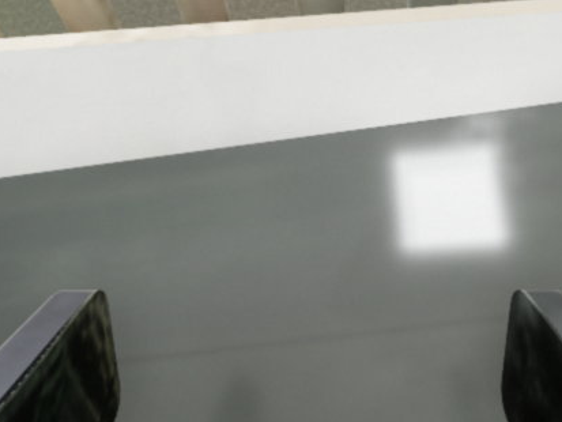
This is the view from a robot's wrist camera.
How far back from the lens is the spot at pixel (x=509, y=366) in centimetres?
Estimated at 7.5 centimetres.
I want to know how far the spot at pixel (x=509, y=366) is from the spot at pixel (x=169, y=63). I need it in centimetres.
Just about 15.6 centimetres.
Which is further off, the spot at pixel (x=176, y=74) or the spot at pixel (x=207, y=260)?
The spot at pixel (x=176, y=74) sits farther back.
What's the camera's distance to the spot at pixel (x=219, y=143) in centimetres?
Close to 16.8 centimetres.
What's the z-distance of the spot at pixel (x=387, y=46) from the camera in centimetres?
I'd estimate 17.3 centimetres.
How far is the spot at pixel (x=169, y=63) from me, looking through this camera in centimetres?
Somewhere near 18.6 centimetres.
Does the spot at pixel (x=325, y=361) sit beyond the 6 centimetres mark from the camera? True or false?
True.
